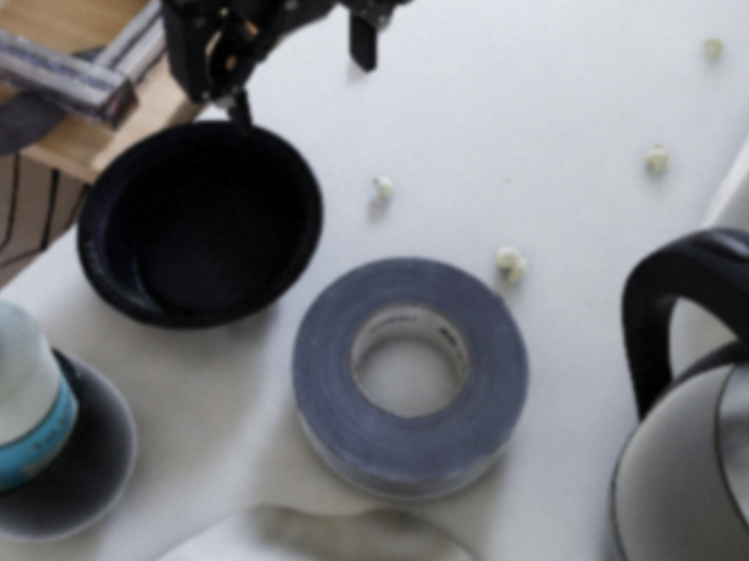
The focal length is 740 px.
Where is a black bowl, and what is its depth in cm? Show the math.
Position in the image: (164, 264)
Opposite edges: (77, 225), (322, 225)
Apparent size = 322 - 77 = 245 px
Physical size ≈ 18.0 cm
Distance = focal length · physical size / apparent size = 740 · 18.0 / 245 = 54.4 cm
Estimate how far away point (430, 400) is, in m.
0.52
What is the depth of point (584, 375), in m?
0.52
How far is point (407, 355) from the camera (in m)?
0.53
